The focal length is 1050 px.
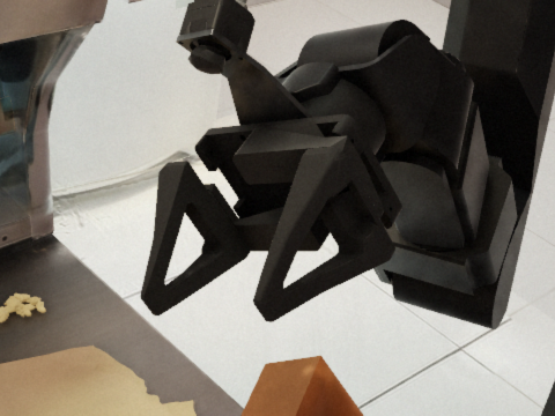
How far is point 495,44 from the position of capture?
2.526 feet

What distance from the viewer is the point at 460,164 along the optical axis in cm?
65.3

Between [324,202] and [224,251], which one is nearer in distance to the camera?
[324,202]

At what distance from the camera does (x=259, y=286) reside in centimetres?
47.1

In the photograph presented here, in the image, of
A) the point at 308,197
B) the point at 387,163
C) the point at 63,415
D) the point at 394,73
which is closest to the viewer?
the point at 308,197

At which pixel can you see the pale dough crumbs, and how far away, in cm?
(5, 312), 81.5 cm

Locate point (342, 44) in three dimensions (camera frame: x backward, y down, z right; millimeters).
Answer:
(-581, -91, 36)

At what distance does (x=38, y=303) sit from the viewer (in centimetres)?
82.8

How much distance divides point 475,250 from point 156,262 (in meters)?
0.292

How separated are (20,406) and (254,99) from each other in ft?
1.082

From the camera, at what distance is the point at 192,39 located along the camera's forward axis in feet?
1.641

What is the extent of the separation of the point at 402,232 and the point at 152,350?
0.221m

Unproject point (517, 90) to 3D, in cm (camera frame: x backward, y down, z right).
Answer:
(-78.0, -8.8, 17.9)

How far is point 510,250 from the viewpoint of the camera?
82.6 cm

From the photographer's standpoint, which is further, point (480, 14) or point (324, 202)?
point (480, 14)

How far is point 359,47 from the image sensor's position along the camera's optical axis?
57.1cm

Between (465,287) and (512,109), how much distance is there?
0.460 ft

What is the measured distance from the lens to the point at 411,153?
0.609 metres
